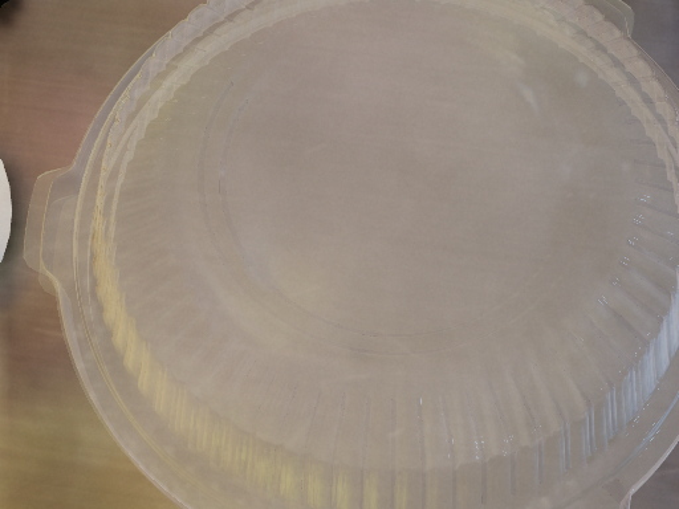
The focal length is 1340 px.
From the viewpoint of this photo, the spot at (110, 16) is 547 millimeters away.
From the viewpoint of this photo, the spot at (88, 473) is 471 millimeters away.
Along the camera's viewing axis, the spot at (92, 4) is 550 millimeters out.
